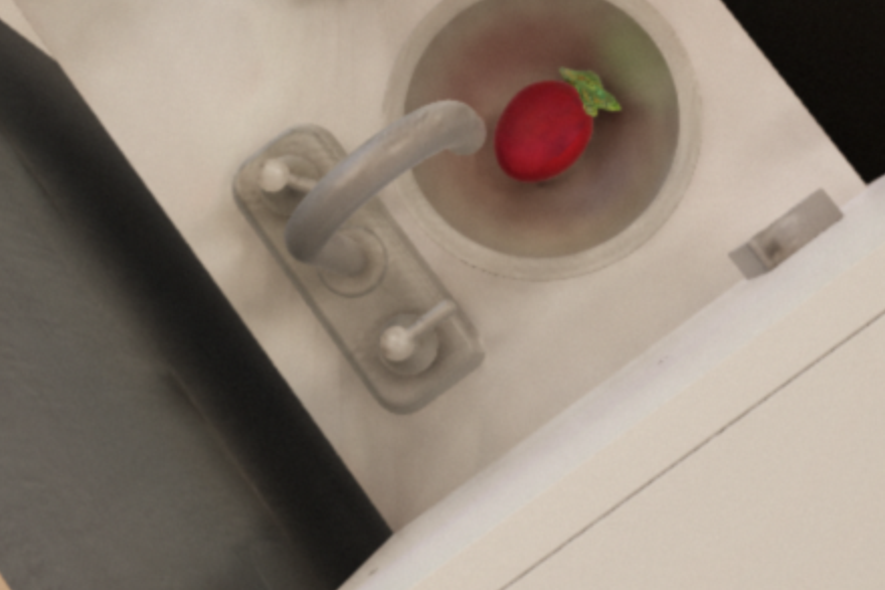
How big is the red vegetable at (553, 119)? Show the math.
True size ≈ 7.3 cm
Edge pixels: (502, 171), (597, 76)
Apparent size = √((597 - 502)² + (171 - 76)²) = 134 px
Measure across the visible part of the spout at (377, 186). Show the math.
True size ≈ 9.2 cm
Edge pixels: (305, 263), (458, 102)
Apparent size = √((458 - 305)² + (263 - 102)²) = 222 px
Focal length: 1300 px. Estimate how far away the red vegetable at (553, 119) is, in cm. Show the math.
Distance = focal length · true size / apparent size = 1300 · 7.3 / 134 = 70.8 cm
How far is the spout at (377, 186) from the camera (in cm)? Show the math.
Distance = focal length · true size / apparent size = 1300 · 9.2 / 222 = 53.9 cm
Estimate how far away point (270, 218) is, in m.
0.664
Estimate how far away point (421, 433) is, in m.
0.660
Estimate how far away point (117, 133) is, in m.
0.691
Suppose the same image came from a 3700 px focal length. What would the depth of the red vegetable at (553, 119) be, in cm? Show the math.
Distance = focal length · true size / apparent size = 3700 · 7.3 / 134 = 201.6 cm
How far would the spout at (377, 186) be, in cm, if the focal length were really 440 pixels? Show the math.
Distance = focal length · true size / apparent size = 440 · 9.2 / 222 = 18.2 cm
